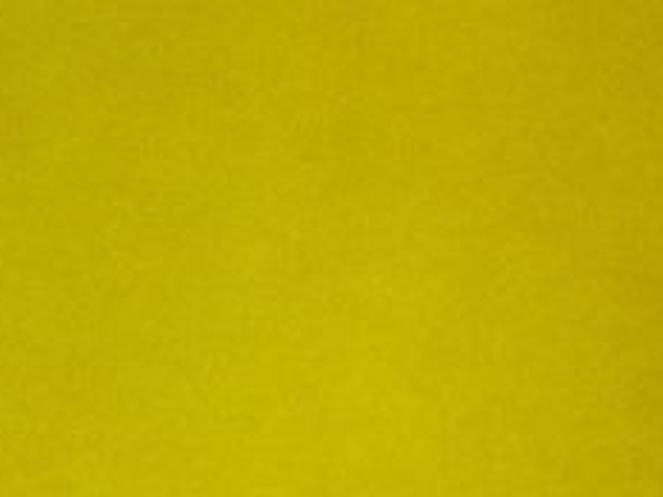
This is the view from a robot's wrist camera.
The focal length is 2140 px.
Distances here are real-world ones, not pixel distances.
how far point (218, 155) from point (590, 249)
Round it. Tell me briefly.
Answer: About 2 cm.
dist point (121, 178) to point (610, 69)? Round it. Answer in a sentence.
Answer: That's roughly 3 cm.
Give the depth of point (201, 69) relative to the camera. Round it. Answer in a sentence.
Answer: The camera is 14 cm from point (201, 69).
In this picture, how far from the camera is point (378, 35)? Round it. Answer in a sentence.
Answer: That's 14 cm.
